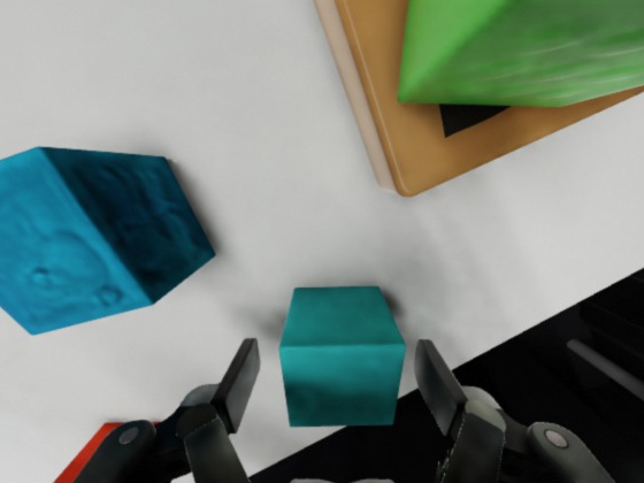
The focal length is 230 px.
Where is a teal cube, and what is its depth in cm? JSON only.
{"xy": [342, 353], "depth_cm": 9.5}
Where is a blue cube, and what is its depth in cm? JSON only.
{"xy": [74, 228], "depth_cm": 7.0}
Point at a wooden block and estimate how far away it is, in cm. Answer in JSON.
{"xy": [400, 156], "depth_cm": 7.9}
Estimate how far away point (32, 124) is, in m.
0.105
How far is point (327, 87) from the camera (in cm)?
10.1
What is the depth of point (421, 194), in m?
0.121
